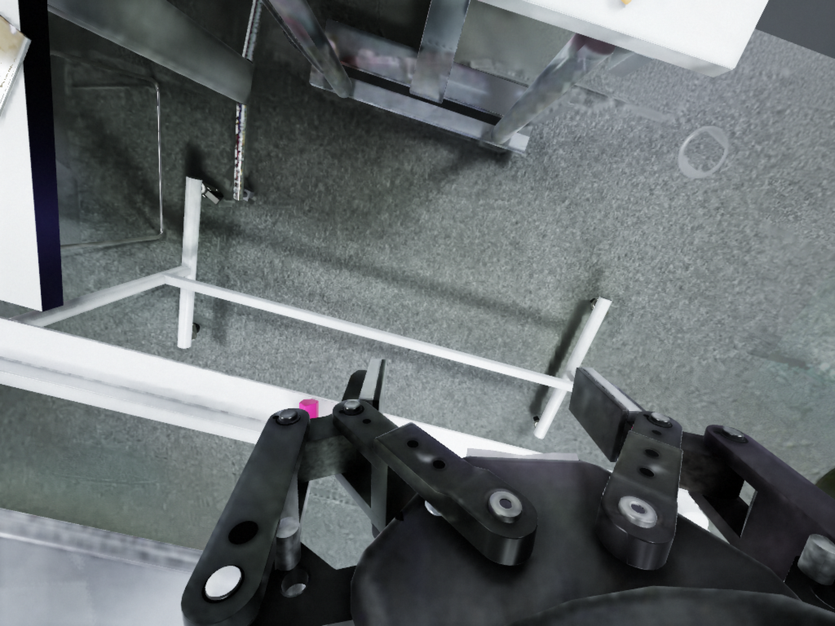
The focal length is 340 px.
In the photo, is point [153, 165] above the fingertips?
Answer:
Yep.
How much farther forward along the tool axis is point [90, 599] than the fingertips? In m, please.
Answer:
0.061 m.
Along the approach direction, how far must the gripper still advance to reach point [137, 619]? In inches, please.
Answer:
2.1 in.
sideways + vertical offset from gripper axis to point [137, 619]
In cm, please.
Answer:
Go 26.8 cm left and 25.9 cm down.
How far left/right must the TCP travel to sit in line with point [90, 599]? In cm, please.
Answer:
31.1 cm left, approximately.
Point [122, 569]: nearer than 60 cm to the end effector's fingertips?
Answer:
yep
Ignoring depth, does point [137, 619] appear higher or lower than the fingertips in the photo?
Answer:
Point [137, 619] is lower in the photo.
